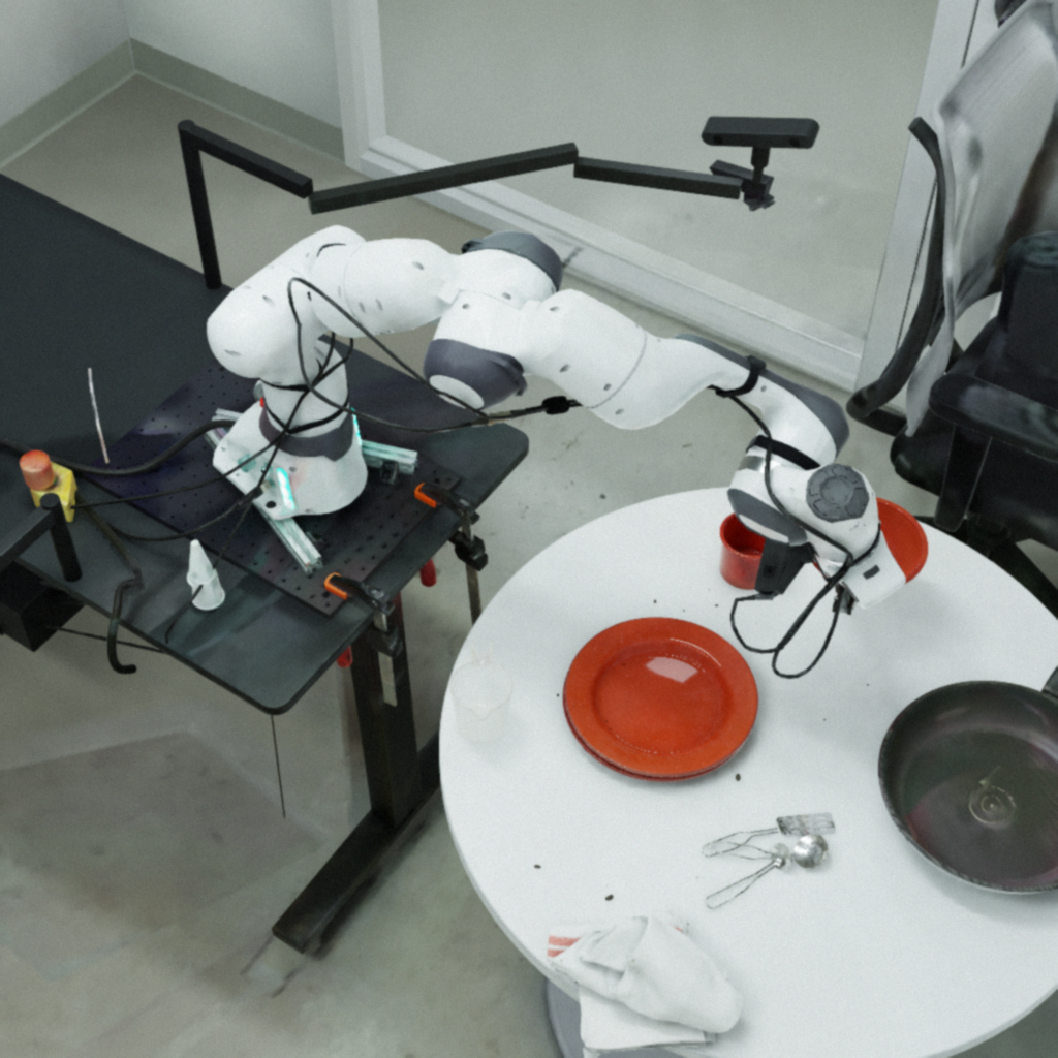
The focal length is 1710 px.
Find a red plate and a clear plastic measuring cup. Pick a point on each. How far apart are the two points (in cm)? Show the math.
Red plate: pixel (680, 713), depth ≈ 228.4 cm
Clear plastic measuring cup: pixel (478, 699), depth ≈ 230.7 cm
Offset in the image plane ≈ 27.1 cm
Depth offset = 230.7 - 228.4 = 2.3 cm
Total distance = √(offset in the image plane² + depth offset²) = √(27.1² + 2.3²) = 27.2 cm
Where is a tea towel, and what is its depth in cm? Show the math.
Pixel: (667, 959)
Edge pixels: (580, 925), (742, 1001)
Span in the image = √((742 - 580)² + (1001 - 925)²) = 179 px
Real span ≈ 21.0 cm
Depth = focal length · real span / span in the image = 1710 · 21.0 / 179 = 200.6 cm
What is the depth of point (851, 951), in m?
2.075
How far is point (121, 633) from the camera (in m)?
3.300
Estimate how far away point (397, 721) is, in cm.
274.5
